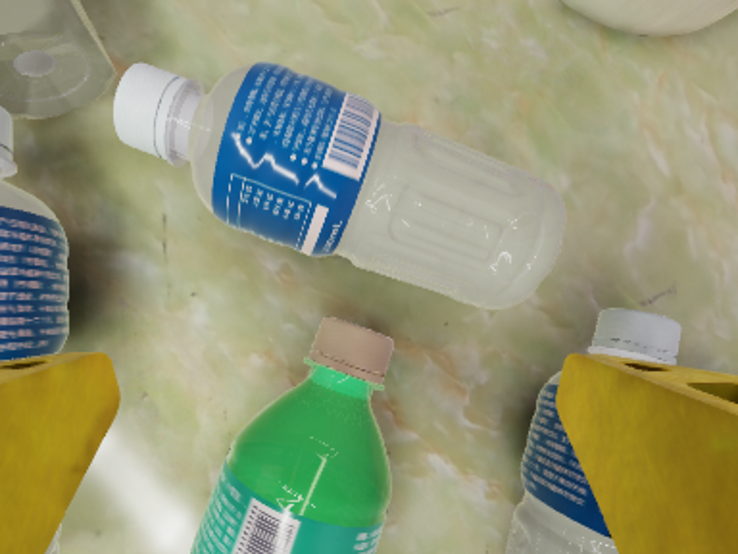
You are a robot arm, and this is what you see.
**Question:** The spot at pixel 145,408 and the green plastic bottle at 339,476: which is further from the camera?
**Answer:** spot at pixel 145,408

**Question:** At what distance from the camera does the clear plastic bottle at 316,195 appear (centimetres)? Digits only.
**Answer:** 13

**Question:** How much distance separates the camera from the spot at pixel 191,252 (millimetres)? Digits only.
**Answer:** 169

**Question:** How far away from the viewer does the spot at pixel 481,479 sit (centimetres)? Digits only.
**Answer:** 19

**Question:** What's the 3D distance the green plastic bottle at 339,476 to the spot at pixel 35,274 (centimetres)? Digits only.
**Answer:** 12

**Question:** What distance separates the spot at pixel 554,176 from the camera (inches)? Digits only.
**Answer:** 9

